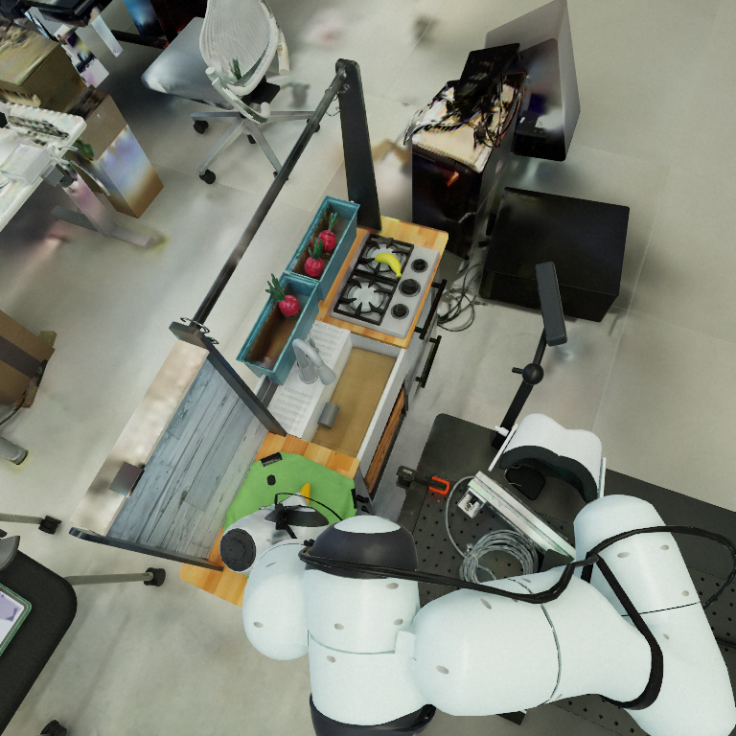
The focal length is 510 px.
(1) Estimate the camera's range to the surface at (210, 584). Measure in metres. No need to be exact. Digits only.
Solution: 1.1
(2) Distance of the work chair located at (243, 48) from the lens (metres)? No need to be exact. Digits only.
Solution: 2.0
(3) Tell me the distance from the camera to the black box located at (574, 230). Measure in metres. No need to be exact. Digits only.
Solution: 1.9
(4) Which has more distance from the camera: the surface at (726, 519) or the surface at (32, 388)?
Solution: surface at (32, 388)
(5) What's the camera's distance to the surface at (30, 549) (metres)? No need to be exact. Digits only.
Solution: 1.8
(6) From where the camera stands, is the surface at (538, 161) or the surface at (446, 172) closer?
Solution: surface at (446, 172)
